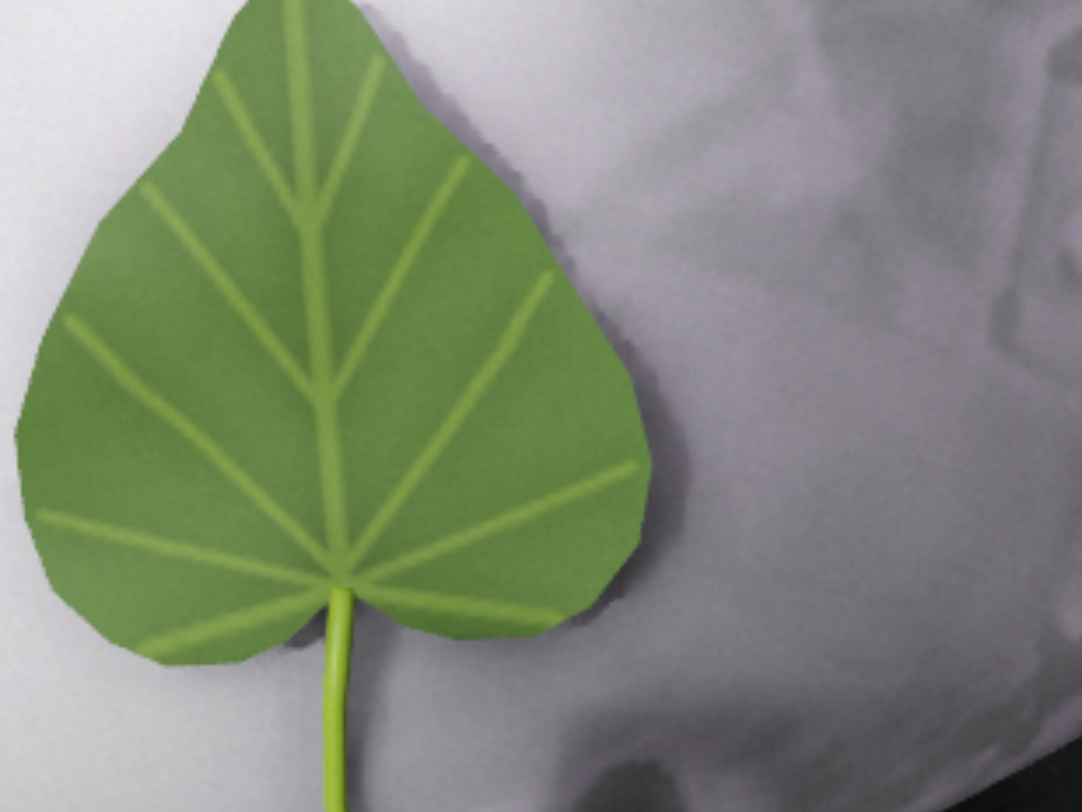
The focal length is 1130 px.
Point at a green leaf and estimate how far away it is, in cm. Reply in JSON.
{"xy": [393, 313], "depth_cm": 12.7}
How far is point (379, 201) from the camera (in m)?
0.126
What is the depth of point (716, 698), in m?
0.142
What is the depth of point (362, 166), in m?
0.125
